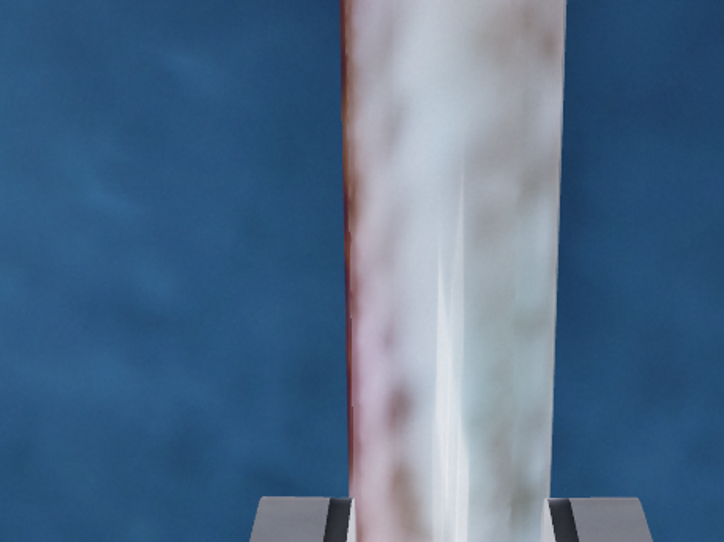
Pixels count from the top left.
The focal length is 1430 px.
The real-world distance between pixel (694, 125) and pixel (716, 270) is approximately 1.9 cm.
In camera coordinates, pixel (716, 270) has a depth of 17.7 cm.
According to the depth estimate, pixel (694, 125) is 17.2 cm from the camera.
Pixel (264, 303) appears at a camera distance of 18.6 cm.
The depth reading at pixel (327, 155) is 17.9 cm.
